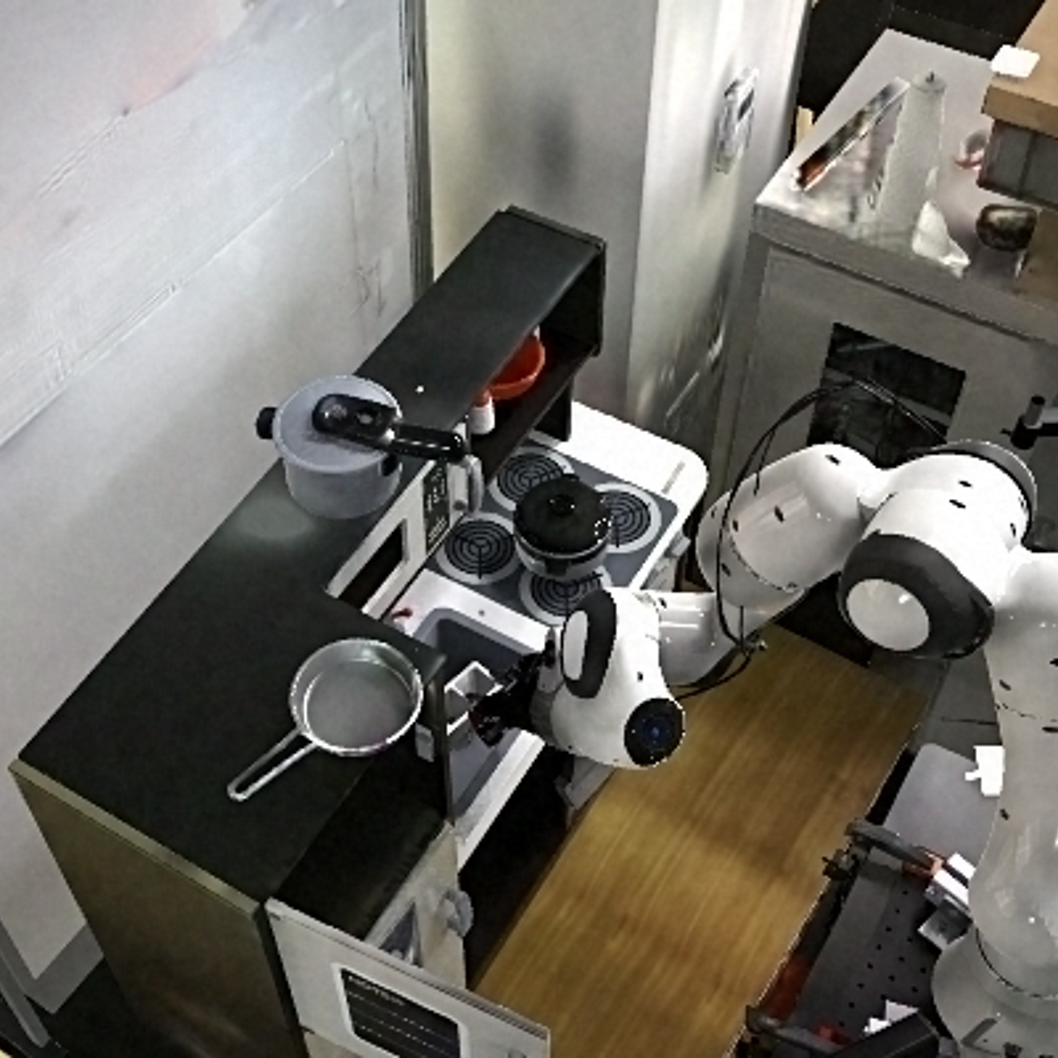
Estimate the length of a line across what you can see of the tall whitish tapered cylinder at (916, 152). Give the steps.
Real size ≈ 20.5 cm
Edges: (890, 224), (944, 79)
Apparent size = √((944 − 890)² + (224 − 79)²) = 155 px
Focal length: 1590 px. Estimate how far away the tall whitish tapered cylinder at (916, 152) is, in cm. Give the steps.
Distance from the camera = focal length × real size ÷ apparent size = 1590 × 20.5 ÷ 155 = 210.3 cm
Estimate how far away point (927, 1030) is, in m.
1.280
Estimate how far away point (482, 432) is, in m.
1.898
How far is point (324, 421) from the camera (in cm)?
156.8
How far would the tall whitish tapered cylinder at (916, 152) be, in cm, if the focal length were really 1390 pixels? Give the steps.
Distance from the camera = focal length × real size ÷ apparent size = 1390 × 20.5 ÷ 155 = 183.8 cm
